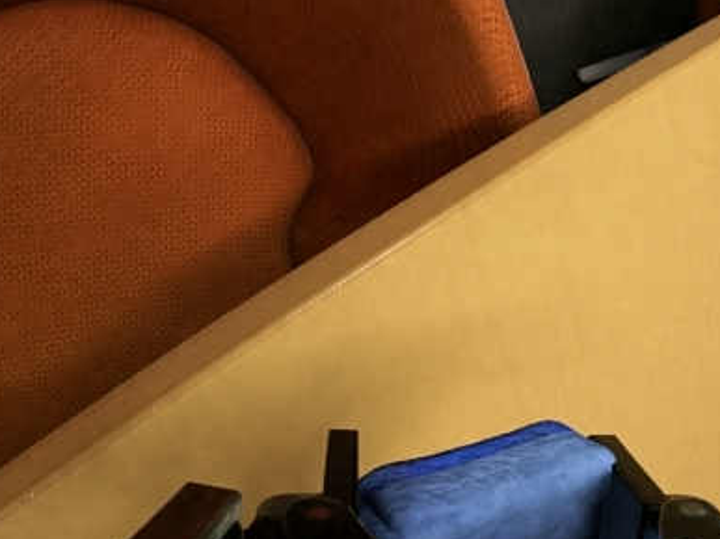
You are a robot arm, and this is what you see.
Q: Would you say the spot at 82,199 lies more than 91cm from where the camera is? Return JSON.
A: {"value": false}
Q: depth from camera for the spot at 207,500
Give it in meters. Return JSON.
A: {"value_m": 0.110}
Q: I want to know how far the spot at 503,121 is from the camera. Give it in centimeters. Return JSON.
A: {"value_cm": 43.4}
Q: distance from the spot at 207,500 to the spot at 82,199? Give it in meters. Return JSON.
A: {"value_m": 0.409}
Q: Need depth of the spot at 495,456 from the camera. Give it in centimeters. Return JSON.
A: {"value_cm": 14.0}
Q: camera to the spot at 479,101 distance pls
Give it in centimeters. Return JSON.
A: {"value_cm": 43.2}
